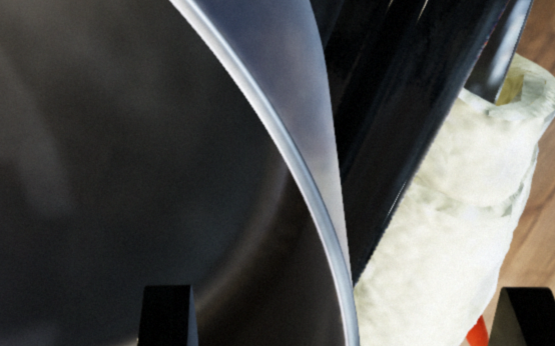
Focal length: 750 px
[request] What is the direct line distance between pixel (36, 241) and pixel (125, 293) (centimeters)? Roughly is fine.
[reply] Roughly 3 cm in a straight line.
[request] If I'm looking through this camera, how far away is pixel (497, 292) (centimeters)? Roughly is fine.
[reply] About 150 cm from the camera.
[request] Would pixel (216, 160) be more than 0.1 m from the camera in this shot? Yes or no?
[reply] yes
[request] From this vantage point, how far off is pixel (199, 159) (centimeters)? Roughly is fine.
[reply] Maybe 19 cm.
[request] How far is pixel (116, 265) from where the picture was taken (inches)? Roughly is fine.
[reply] That's 8 in.
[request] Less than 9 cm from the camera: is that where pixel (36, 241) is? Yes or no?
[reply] no
